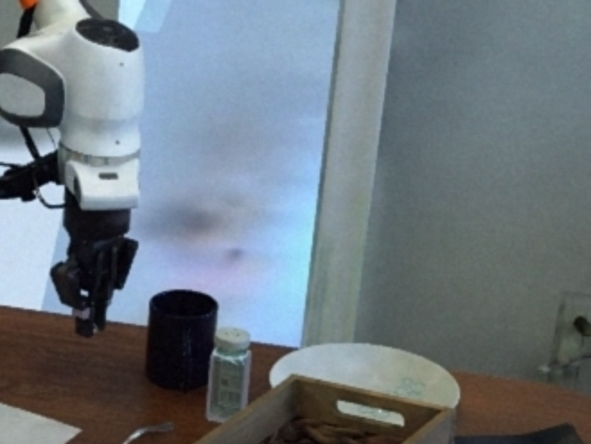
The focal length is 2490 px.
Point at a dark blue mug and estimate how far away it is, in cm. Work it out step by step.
Position in the image: (193, 329)
Opposite edges: (176, 389), (185, 289)
Apparent size = √((185 − 176)² + (389 − 289)²) = 100 px
True size ≈ 12.3 cm
Depth = focal length × true size ÷ apparent size = 2490 × 12.3 ÷ 100 = 306.3 cm
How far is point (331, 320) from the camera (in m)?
4.555
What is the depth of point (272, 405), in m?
2.654
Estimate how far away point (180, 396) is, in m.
2.909
